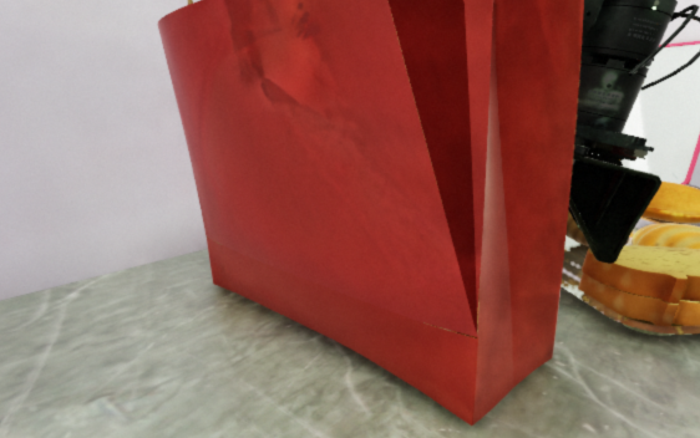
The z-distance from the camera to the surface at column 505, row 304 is 29.1 centimeters.
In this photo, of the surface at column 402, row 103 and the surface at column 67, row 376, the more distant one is the surface at column 67, row 376.
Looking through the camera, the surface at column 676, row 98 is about 88.6 centimeters away.
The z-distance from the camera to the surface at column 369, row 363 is 33.7 centimeters.
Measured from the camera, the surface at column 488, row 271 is 26.5 centimeters away.
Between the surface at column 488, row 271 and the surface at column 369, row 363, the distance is 12.6 centimeters.
